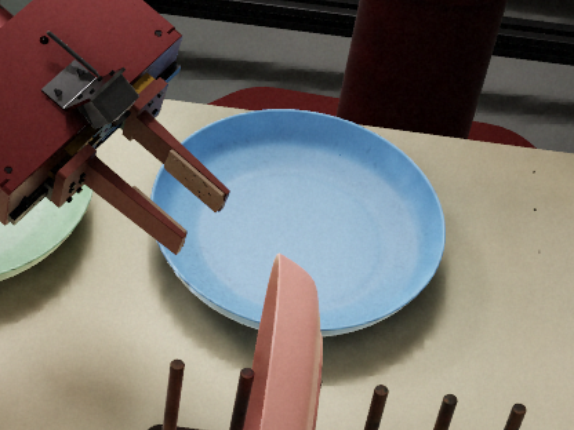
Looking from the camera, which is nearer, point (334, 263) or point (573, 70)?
point (334, 263)

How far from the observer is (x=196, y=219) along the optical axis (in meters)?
1.132

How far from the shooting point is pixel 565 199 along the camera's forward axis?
1194mm

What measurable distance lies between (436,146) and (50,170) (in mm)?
365

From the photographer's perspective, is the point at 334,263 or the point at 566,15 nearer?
the point at 334,263

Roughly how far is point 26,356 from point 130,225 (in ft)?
0.418

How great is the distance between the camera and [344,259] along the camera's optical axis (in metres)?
1.125

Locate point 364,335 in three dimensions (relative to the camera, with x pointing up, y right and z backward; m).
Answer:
(-0.076, 0.049, -1.090)

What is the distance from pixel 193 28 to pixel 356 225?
133.7cm

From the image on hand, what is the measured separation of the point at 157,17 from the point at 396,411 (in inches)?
11.16

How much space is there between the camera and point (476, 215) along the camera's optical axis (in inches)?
46.18

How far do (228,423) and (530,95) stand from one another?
4.868 feet

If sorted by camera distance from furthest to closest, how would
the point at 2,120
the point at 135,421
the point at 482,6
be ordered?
the point at 482,6 > the point at 135,421 > the point at 2,120

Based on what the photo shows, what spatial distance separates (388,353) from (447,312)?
5.5 cm

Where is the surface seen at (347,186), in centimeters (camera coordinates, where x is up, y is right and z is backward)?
(1.9, 4.1, -116.9)

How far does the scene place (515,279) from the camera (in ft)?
3.735

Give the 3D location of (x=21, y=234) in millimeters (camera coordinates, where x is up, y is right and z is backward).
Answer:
(-13, -171, -1104)

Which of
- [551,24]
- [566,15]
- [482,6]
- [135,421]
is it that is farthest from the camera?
[566,15]

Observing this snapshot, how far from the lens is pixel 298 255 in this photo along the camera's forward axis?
3.681ft

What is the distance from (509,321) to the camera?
3.651ft

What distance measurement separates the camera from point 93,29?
0.957 meters

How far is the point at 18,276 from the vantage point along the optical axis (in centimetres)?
108.7
